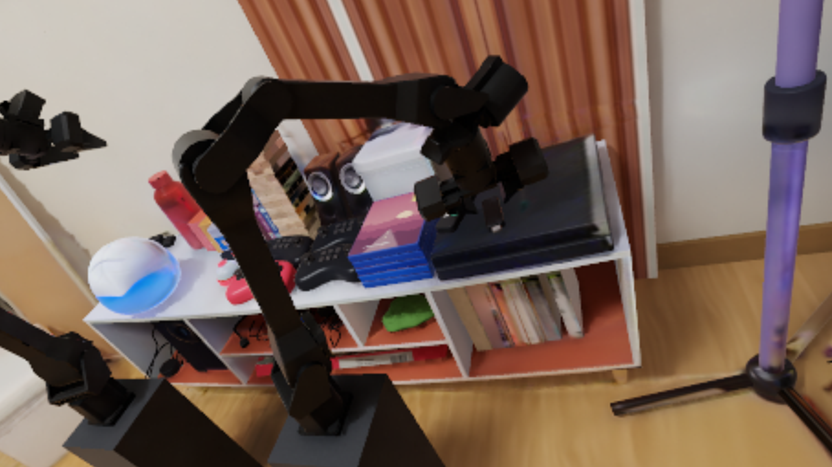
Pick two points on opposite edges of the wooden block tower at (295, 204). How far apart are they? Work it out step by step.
Real size ≈ 9.7 cm
Opposite edges: (271, 217), (311, 197)
Size in the image = sqrt((311 - 271)^2 + (217 - 197)^2) = 45 px
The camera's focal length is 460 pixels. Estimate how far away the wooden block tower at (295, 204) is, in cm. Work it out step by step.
Depth = focal length * real size / size in the image = 460 * 9.7 / 45 = 99.2 cm
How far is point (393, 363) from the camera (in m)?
1.010
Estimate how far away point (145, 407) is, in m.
0.809
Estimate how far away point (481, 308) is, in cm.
85.5
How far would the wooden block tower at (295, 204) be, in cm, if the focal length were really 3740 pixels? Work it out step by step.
Depth = focal length * real size / size in the image = 3740 * 9.7 / 45 = 806.2 cm
